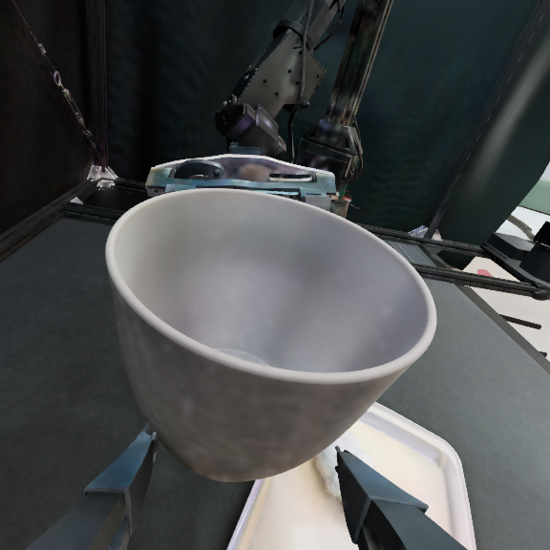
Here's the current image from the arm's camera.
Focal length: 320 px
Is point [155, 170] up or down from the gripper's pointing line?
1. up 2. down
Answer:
1
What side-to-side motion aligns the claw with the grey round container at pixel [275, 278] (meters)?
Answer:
right by 0.019 meters
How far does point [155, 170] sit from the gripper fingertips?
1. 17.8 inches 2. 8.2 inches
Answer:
2
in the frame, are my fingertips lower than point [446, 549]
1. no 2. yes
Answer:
1
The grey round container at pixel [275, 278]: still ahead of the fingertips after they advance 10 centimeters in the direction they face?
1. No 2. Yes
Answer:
1
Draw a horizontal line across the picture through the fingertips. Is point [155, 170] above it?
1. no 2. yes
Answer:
2
